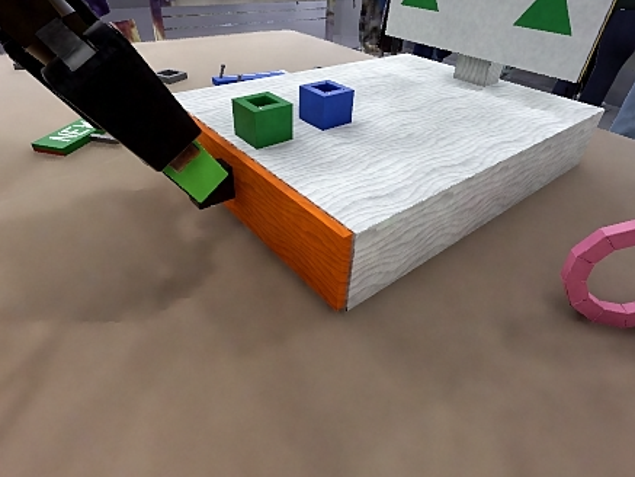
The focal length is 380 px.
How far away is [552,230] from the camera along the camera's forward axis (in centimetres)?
27.4

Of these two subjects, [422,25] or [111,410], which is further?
[422,25]

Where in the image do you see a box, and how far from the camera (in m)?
[470, 144], 0.257 m

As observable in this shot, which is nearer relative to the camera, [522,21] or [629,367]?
[629,367]

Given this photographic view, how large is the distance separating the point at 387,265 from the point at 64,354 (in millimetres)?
164

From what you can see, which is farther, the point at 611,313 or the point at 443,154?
the point at 443,154

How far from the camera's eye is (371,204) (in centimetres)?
19.5

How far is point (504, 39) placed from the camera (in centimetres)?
31.5

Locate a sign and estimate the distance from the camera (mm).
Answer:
(58,147), 328 mm

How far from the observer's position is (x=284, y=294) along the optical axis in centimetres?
21.7

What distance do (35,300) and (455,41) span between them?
1.245 ft

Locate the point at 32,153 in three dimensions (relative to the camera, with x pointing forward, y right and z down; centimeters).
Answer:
(33.4, -24.7, -7.5)

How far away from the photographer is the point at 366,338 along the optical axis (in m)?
0.196

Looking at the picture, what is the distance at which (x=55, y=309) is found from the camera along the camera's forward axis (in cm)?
20.3

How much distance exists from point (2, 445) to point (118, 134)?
127 millimetres

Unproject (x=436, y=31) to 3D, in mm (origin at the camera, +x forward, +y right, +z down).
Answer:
(359, 115, -200)

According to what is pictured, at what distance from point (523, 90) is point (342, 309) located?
29.7 centimetres

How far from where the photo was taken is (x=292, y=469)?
0.487 feet

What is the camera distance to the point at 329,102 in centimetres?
25.5
